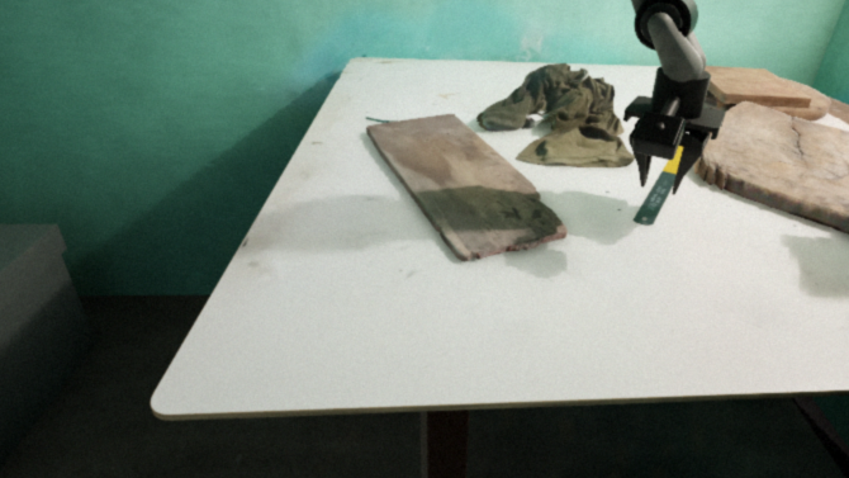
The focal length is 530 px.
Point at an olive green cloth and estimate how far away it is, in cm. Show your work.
Location: (586, 119)
Opposite edges: (478, 115), (615, 115)
Size in the image = 615 − 478 = 137 px
Actual size ≈ 21.9 cm
Depth = focal length × actual size / size in the image = 530 × 21.9 / 137 = 84.7 cm
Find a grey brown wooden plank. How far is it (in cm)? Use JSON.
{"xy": [427, 161], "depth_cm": 71.4}
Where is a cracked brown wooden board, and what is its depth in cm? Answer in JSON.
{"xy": [776, 141], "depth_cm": 79.0}
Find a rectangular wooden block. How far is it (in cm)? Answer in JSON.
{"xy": [773, 93], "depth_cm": 96.9}
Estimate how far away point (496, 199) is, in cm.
63.5
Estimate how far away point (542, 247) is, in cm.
57.1
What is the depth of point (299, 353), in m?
0.424
